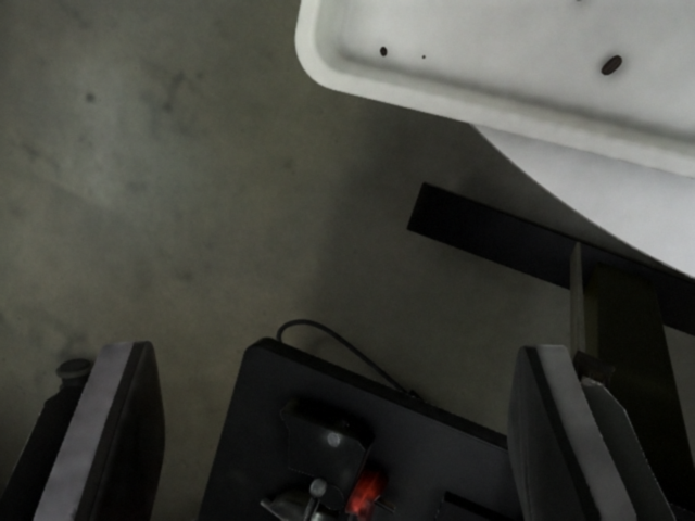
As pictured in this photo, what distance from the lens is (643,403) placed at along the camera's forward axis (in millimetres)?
765

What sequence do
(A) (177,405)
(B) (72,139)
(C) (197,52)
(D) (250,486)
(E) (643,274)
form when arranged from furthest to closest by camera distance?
(A) (177,405) → (B) (72,139) → (C) (197,52) → (E) (643,274) → (D) (250,486)

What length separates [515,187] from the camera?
123.7 cm

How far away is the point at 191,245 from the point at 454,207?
1.576ft

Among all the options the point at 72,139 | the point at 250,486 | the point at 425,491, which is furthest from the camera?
the point at 72,139

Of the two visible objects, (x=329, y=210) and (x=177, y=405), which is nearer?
(x=329, y=210)

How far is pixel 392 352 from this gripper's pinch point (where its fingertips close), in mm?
1248

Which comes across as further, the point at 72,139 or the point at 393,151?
the point at 72,139

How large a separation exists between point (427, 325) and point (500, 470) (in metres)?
0.874

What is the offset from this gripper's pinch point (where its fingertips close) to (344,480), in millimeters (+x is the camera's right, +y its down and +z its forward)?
(0, 108, 341)

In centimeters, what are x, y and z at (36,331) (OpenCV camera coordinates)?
(-58.9, 13.5, 156.1)

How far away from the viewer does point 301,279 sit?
1.378 m

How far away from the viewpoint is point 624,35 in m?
0.473

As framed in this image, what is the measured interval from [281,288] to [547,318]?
43.9 cm

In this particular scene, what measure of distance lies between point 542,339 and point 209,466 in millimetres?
667

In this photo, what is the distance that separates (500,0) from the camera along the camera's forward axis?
486 millimetres

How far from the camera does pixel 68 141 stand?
4.683 feet

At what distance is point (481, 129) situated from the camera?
51.6cm

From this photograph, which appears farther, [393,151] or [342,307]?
[342,307]

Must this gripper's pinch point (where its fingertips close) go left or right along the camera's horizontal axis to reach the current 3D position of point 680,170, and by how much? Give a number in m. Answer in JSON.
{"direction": "right", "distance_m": 0.187}

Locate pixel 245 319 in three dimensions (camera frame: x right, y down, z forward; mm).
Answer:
(-176, 102, 1428)

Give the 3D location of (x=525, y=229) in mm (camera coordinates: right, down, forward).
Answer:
(253, -44, 1176)

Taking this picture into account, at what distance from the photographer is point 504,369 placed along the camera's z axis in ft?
4.339

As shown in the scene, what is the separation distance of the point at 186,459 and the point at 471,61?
121.8 centimetres

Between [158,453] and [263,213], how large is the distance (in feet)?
4.093

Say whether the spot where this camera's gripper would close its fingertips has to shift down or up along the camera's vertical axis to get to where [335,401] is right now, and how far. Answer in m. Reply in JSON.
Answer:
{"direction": "down", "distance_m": 0.065}

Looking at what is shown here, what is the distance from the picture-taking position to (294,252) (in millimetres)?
1367
